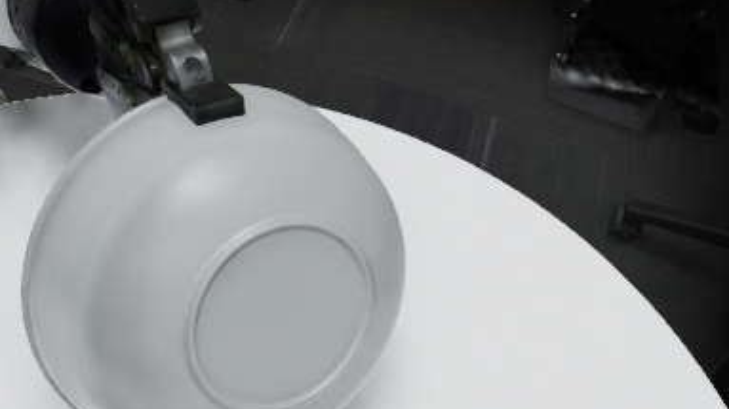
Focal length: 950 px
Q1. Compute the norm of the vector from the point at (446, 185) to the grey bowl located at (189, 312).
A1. 0.265 metres

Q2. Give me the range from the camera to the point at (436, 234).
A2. 0.569 metres

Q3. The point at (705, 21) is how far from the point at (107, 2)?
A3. 1.763 metres

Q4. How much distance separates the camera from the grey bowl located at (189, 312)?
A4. 0.365 metres

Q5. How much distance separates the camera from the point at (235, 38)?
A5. 1.750 metres

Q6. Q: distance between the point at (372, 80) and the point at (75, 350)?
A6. 1.395 metres

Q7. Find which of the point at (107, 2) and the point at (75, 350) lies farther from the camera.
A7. the point at (107, 2)

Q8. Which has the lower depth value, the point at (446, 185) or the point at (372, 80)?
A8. the point at (446, 185)

